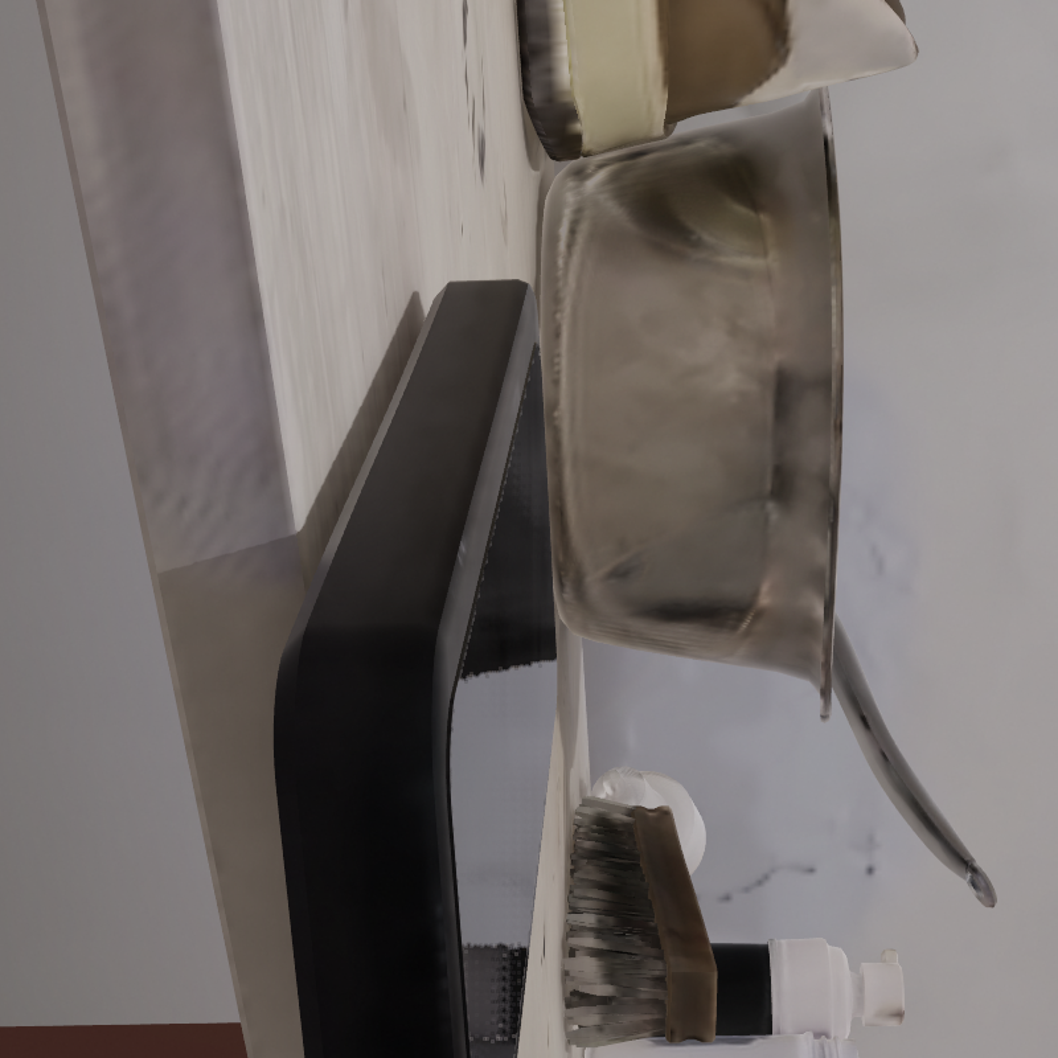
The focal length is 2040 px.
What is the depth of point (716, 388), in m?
0.60
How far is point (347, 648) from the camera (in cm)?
19.6
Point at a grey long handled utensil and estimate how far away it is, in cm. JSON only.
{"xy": [844, 677], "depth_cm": 65.0}
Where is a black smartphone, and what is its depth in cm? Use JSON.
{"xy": [366, 687], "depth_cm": 19.3}
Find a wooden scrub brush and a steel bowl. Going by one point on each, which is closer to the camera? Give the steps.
Wooden scrub brush: at (620, 872), depth ≈ 71.5 cm
Steel bowl: at (746, 422), depth ≈ 59.9 cm
Comparison: 59.9 < 71.5
Closer: steel bowl
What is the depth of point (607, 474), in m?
0.61
